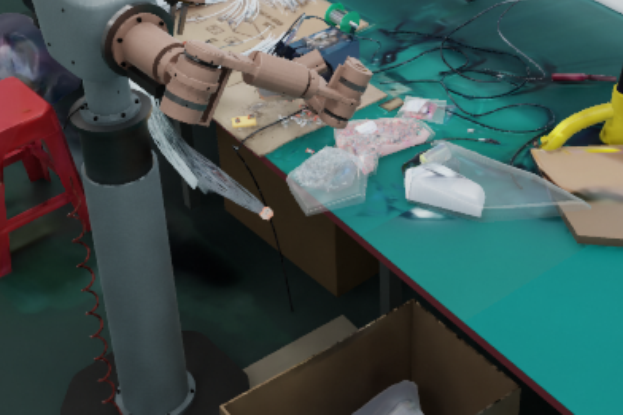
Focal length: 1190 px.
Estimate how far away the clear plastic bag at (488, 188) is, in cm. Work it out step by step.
Actual size ≈ 37.5 cm
Edge pixels: (413, 167), (566, 211)
Size in the image = sqrt((566 - 413)^2 + (211 - 167)^2) = 159 px
Depth = focal length * actual size / size in the image = 1190 * 37.5 / 159 = 280.7 cm
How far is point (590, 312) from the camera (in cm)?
250.6
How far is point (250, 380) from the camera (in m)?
3.319
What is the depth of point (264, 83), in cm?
242.8
